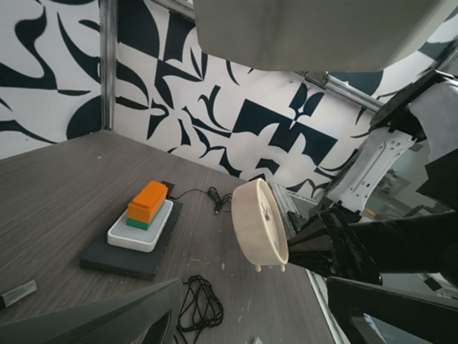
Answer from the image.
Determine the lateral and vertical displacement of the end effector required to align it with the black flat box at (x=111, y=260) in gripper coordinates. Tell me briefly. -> The gripper should go 18.2cm to the left and 4.5cm down.
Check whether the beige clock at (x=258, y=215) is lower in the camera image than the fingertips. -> Nope.
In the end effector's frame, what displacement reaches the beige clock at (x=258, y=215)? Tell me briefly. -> Go 2.0cm to the right, 2.6cm up and 8.4cm forward.
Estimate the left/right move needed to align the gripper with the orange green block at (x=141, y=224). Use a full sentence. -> The off-center distance of the orange green block at (x=141, y=224) from the gripper centerline is 15.4cm to the left.
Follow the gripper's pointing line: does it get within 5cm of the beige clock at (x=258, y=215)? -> Yep.
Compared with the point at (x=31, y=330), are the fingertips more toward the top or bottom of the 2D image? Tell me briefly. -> The fingertips are closer to the top edge than the point at (x=31, y=330).
